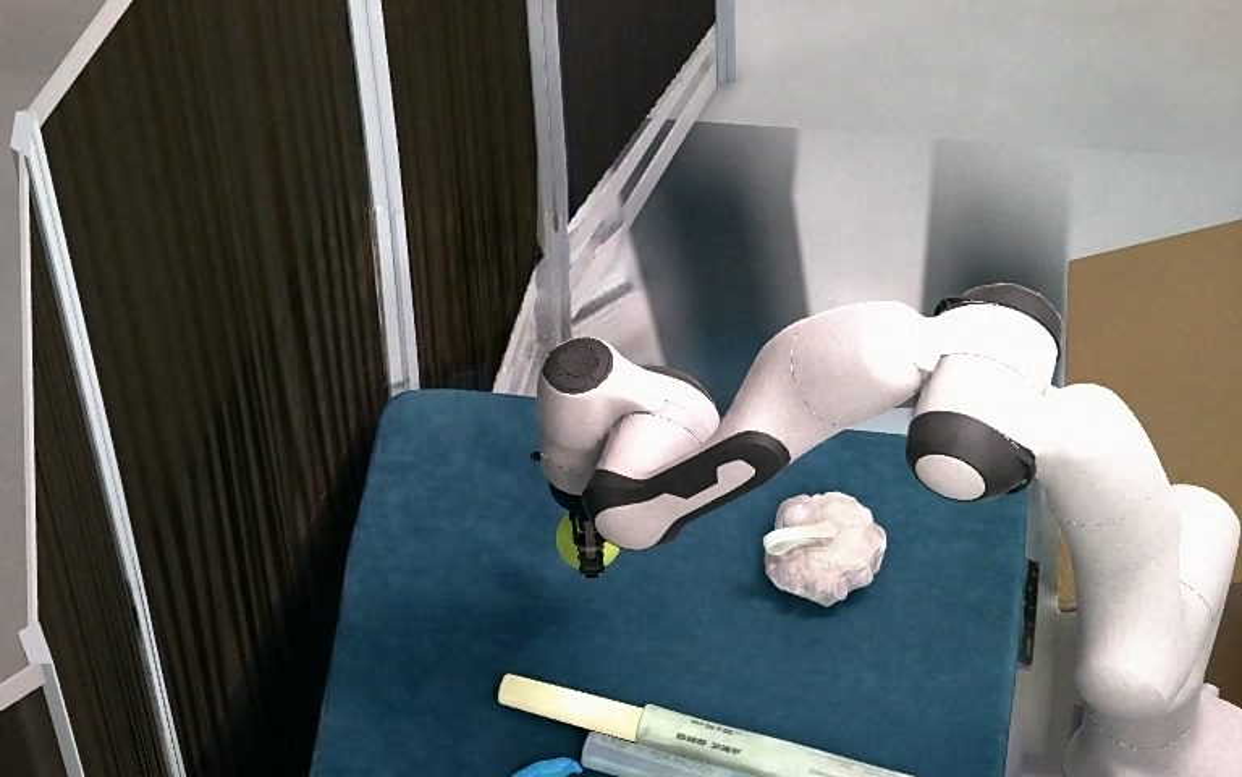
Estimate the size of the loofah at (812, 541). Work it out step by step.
Physical size ≈ 11.8 cm
Opposite edges: (774, 527), (879, 566)
Size in pixels = sqrt((879 - 774)^2 + (566 - 527)^2) = 112 px
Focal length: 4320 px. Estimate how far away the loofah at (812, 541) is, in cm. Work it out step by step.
Distance = focal length * physical size / size in pixels = 4320 * 11.8 / 112 = 455.1 cm
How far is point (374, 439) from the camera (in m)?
4.708
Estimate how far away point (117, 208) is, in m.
3.930
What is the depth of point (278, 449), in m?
4.566
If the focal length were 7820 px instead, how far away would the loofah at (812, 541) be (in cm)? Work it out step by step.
Distance = focal length * physical size / size in pixels = 7820 * 11.8 / 112 = 823.9 cm
